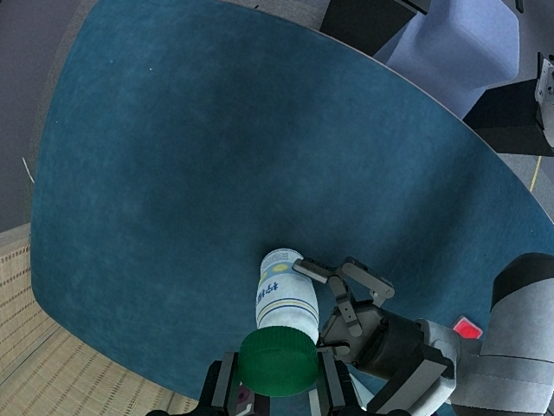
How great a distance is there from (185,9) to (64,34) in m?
1.572

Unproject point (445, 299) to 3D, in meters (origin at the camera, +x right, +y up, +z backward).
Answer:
(0.317, -0.172, -0.367)

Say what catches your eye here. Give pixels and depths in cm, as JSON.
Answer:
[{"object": "green cap", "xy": [266, 364], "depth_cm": 9.9}]

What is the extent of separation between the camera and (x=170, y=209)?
329mm

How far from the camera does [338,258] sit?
1.132ft

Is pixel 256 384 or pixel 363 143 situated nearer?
pixel 256 384

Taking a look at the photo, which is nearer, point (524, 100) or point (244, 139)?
point (244, 139)

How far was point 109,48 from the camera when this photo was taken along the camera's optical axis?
0.275m

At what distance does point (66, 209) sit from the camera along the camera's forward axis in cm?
32.7

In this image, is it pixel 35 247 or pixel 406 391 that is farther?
pixel 35 247

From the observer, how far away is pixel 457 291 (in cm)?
36.5

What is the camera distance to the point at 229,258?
0.344 metres

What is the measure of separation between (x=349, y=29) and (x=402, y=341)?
553mm

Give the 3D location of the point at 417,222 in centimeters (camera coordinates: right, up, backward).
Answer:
(21.6, -2.2, -33.6)

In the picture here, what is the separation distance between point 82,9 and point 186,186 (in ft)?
5.610

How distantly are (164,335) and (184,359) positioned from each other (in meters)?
0.064

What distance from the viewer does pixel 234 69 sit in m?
0.291

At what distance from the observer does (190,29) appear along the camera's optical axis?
0.276m
